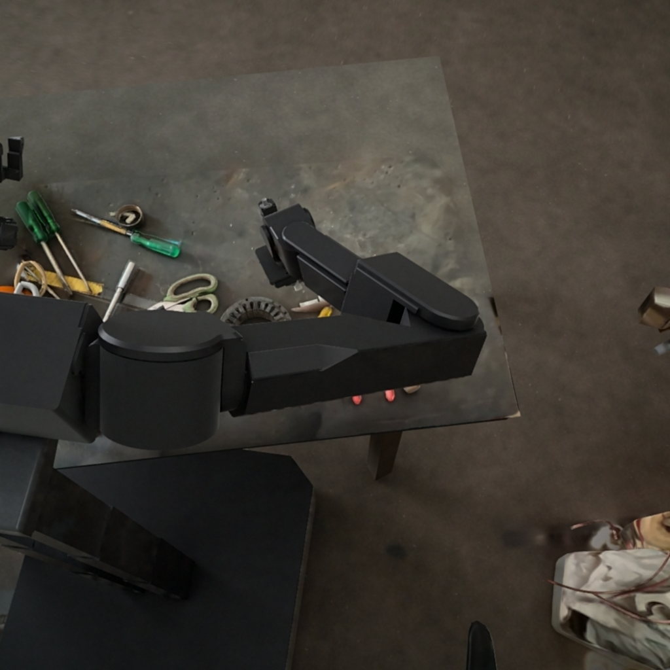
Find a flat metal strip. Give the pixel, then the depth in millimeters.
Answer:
(104, 293), 1394 millimeters

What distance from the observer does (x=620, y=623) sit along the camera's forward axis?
5.331 feet

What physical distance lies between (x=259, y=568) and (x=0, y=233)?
3.749ft

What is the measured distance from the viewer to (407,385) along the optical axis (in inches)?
36.23

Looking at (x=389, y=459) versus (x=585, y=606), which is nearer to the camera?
(x=585, y=606)

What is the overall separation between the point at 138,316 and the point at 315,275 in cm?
33.3

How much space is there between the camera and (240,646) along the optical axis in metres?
1.628

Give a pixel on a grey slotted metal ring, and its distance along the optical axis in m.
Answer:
(265, 309), 1.374 m

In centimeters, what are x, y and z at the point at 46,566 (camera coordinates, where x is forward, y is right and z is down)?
(169.3, -63.1, 50.7)

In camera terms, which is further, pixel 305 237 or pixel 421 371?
pixel 305 237

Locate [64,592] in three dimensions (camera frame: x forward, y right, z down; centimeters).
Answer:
(167.2, -58.4, 55.5)

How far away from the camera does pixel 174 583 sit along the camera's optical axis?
152.3cm

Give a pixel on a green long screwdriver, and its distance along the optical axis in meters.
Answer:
[50, 224], 1.426 meters

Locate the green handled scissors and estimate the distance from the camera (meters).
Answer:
[189, 305], 1.368 meters

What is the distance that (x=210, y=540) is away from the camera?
1.713 meters

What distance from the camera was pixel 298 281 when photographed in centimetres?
132.2

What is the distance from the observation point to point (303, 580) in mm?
1836

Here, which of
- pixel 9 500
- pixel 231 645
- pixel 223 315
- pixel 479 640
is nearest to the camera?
pixel 9 500

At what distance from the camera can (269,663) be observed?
161.5 cm

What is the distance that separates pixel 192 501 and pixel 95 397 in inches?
41.17

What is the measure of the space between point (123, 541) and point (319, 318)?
528 millimetres
